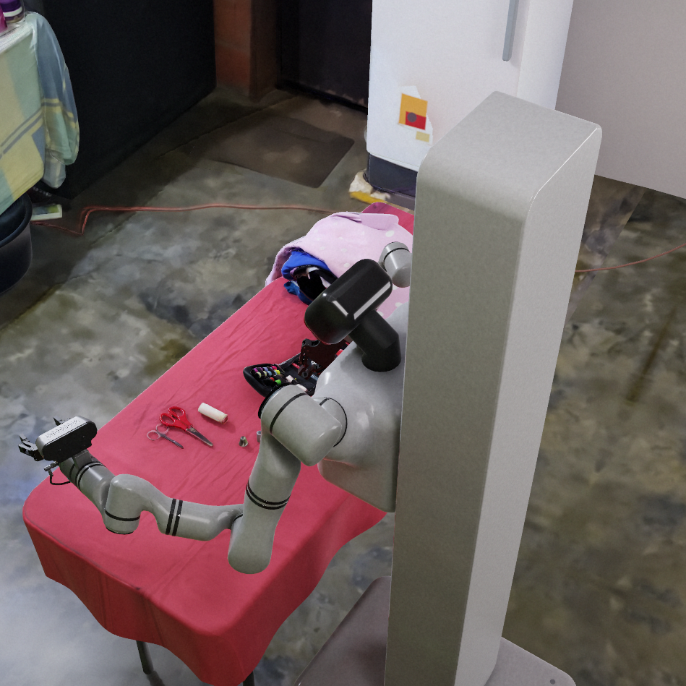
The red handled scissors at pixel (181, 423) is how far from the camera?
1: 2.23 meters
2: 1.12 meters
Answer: 1
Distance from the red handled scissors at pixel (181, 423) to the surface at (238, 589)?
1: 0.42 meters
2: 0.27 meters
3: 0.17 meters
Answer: 1
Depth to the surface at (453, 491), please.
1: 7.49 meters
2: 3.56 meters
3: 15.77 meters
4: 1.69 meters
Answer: 4
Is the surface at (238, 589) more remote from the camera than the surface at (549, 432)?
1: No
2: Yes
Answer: 1
